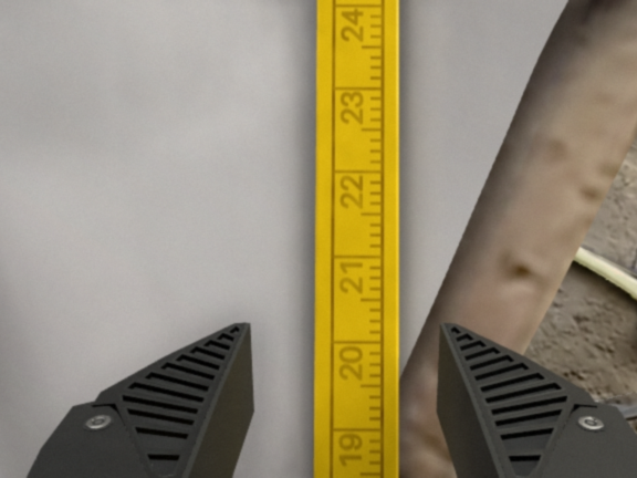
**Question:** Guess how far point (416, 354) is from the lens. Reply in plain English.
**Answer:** It's 18.7 centimetres away.

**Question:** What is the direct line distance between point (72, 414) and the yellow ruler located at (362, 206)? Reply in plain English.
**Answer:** My estimate is 9.5 centimetres.

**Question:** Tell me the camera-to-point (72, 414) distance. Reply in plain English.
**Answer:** It's roughly 11.9 centimetres from the lens.

